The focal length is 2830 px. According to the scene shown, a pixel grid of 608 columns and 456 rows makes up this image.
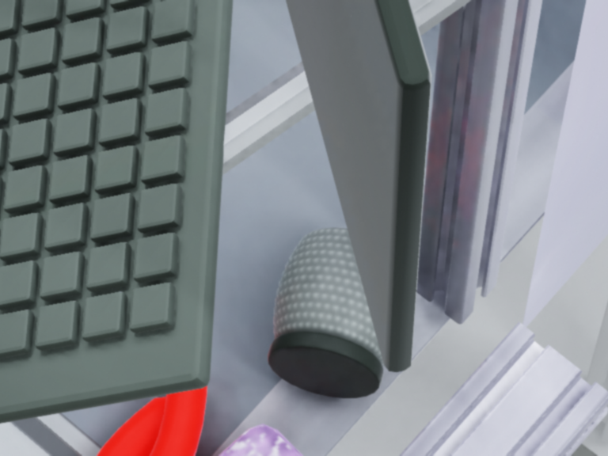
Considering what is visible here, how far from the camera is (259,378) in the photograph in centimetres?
138.9

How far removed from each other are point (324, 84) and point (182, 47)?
0.473 ft

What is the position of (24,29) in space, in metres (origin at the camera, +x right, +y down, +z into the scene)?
(-0.104, -0.074, 1.053)

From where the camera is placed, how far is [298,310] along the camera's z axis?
4.403ft

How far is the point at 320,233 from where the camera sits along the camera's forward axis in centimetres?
136.2

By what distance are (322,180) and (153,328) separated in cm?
47.7

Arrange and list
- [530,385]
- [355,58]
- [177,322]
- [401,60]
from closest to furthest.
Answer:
[401,60]
[355,58]
[177,322]
[530,385]

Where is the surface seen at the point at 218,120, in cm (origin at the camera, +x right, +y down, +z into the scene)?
(-3.0, -3.8, 99.3)

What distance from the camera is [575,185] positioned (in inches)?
53.20

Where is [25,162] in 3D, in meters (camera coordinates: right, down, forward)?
(-0.100, -0.024, 1.021)

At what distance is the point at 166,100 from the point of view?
0.998 metres

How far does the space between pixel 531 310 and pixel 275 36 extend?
0.194 meters

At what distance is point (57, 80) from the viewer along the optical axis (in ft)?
3.393

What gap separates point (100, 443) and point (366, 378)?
5.38 inches

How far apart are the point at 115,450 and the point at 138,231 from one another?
37.7 cm

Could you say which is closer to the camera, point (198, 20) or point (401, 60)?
point (401, 60)

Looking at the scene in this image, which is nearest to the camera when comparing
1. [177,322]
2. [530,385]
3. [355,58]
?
[355,58]

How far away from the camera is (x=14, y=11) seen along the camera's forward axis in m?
1.053

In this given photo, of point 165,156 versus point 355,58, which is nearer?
point 355,58

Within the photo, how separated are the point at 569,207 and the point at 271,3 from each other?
0.205 meters

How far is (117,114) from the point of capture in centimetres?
100.6

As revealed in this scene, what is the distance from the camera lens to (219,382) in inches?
54.64

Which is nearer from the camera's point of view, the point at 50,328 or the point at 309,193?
the point at 50,328
